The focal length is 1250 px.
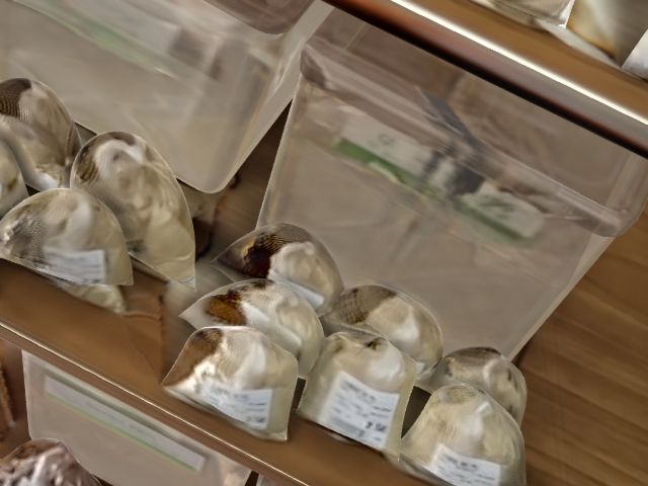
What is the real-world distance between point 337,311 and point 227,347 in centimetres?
8.8

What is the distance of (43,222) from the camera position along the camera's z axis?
73.2 cm

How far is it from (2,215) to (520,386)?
33.0 centimetres

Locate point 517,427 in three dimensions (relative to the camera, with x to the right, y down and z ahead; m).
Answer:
(0.112, 0.107, 0.723)

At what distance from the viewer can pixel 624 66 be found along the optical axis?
0.460 meters

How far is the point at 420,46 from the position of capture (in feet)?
1.523

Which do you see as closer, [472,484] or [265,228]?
[472,484]

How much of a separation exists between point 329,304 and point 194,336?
0.093 metres

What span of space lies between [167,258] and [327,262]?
0.099 metres

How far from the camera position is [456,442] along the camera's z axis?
0.718 meters

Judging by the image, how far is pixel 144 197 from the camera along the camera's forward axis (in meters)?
0.752

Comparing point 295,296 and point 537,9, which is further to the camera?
point 295,296

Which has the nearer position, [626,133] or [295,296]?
[626,133]

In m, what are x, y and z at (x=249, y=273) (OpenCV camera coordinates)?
(-0.046, 0.019, 0.766)

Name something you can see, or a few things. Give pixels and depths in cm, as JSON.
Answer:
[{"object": "filled bag", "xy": [165, 239], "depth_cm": 76.3}]

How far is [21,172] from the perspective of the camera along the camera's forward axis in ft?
2.545

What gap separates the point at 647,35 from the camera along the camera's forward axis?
452mm

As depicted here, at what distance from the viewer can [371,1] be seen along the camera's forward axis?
1.505ft
